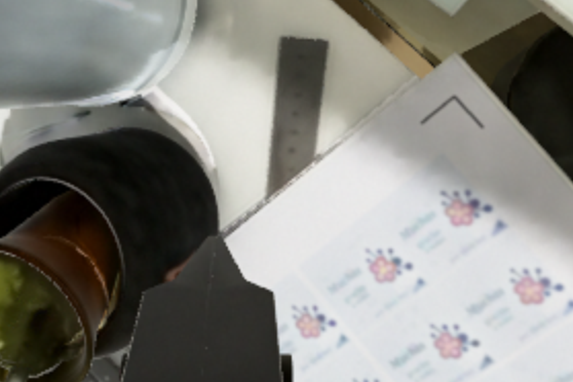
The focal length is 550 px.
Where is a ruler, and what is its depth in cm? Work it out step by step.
Pixel: (307, 68)
Endpoints: (289, 184), (305, 39)
Span in the image = sqrt((305 - 289)^2 + (184 - 39)^2) = 146 px
True span: about 7.8 cm
Distance = focal length * true span / span in the image = 550 * 7.8 / 146 = 29.4 cm
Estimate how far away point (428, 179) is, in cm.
27.4
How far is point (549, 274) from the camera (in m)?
0.263
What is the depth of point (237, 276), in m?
0.112
